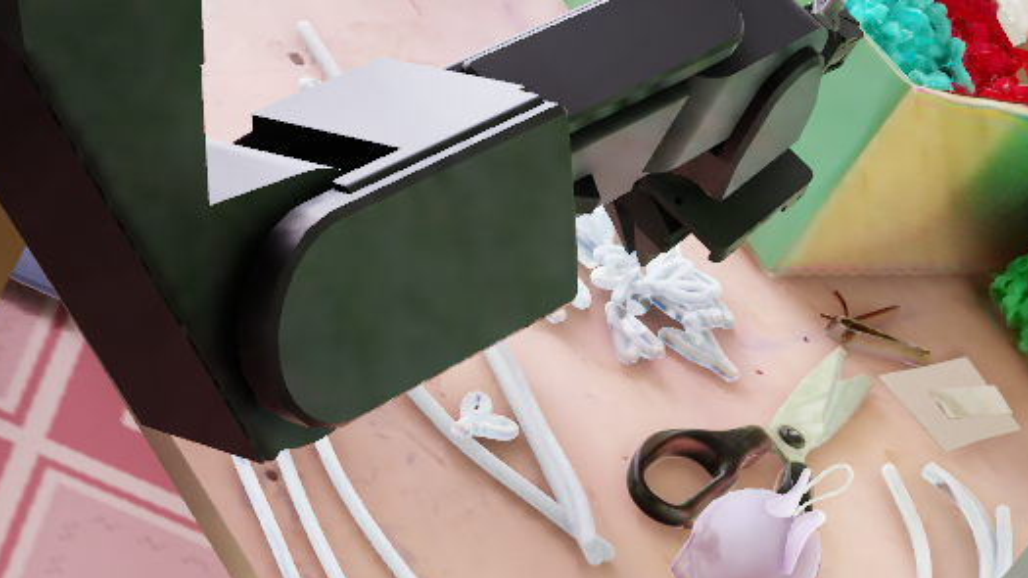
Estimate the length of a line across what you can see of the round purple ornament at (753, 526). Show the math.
Actual size: about 5.2 cm
Edge pixels: (711, 505), (820, 560)
Size in the image = sqrt((820 - 711)^2 + (560 - 505)^2) = 122 px
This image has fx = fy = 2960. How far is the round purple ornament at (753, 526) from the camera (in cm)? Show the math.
Distance = focal length * actual size / size in the image = 2960 * 5.2 / 122 = 126.2 cm
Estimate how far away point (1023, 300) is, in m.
1.64
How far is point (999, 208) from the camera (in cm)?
162.1
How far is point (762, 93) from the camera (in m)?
1.25
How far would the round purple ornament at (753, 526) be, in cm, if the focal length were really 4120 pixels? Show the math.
Distance = focal length * actual size / size in the image = 4120 * 5.2 / 122 = 175.6 cm
